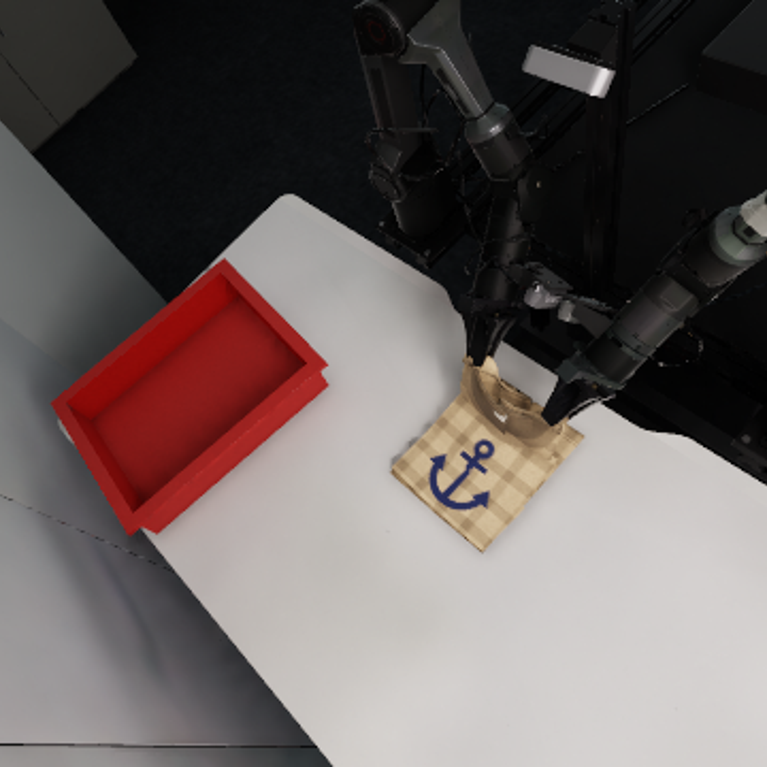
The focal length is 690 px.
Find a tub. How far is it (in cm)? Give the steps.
Pixel: (201, 412)
Edges: (93, 477), (280, 315)
Apparent size = √((280 − 93)² + (477 − 315)²) = 247 px
Physical size ≈ 37.9 cm
Depth = focal length × physical size / apparent size = 690 × 37.9 / 247 = 105.9 cm
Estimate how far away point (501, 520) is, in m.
0.891
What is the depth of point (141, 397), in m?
1.187
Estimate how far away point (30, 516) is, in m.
1.077
